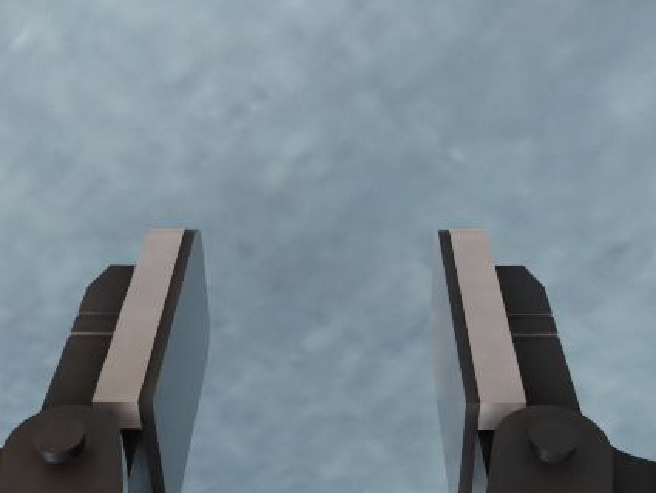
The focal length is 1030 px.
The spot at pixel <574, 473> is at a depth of 4.0 inches.
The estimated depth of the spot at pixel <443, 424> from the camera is 5.3 inches.
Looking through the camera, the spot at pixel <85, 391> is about 4.7 inches away.
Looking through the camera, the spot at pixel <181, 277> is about 5.2 inches away.
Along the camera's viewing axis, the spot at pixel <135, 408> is 4.4 inches out.
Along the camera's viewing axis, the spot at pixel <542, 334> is 5.0 inches out.
